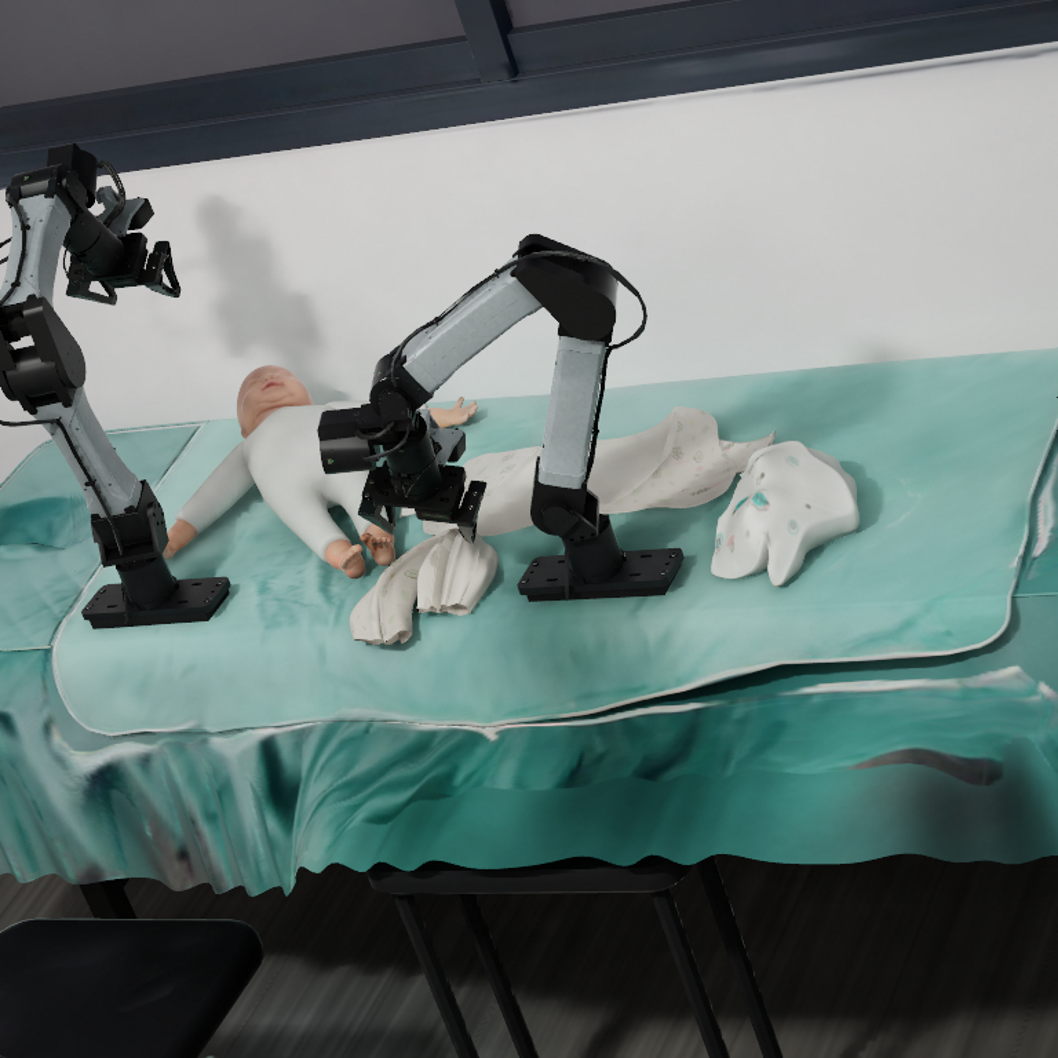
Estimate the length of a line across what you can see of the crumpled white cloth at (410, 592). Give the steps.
True size ≈ 20.0 cm
Edges: (350, 619), (497, 554)
Apparent size = √((497 - 350)² + (619 - 554)²) = 161 px
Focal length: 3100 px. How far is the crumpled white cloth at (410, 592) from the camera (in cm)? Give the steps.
Distance from the camera = focal length × true size / apparent size = 3100 × 20.0 / 161 = 385.1 cm
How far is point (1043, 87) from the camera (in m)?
3.77
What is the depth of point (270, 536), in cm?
409.7
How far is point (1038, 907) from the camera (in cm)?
404.6
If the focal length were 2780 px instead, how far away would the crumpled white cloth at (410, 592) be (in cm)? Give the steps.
Distance from the camera = focal length × true size / apparent size = 2780 × 20.0 / 161 = 345.3 cm
